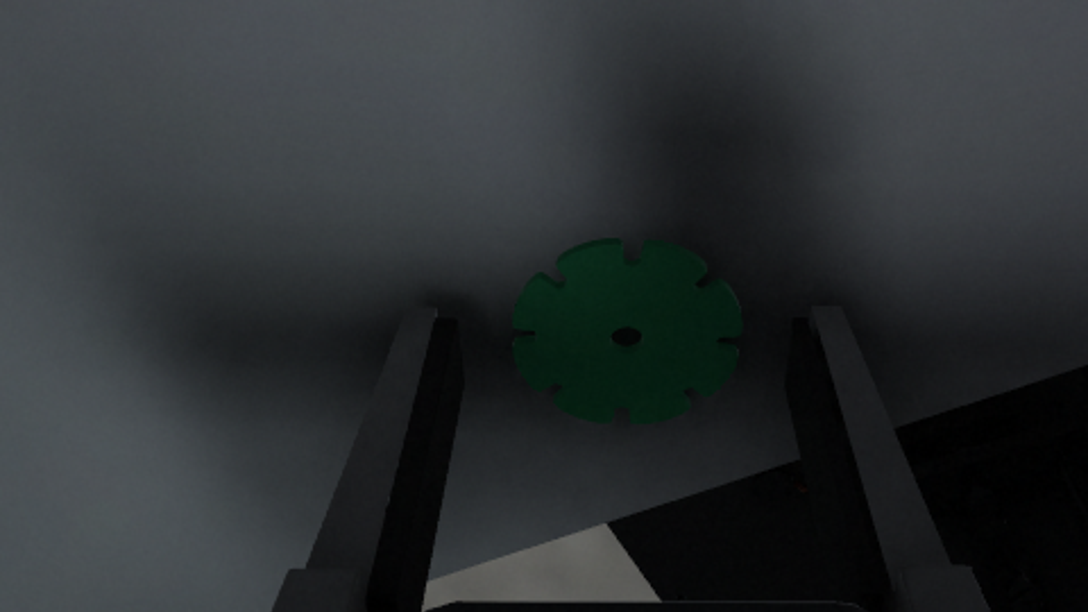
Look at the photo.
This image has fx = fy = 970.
What's the grasp width for the green snowflake block at x=672, y=270 (m)? Digits only.
Answer: 0.030
What distance is the green snowflake block at x=672, y=270 from the camera at (m)? Digits only.
Answer: 0.133
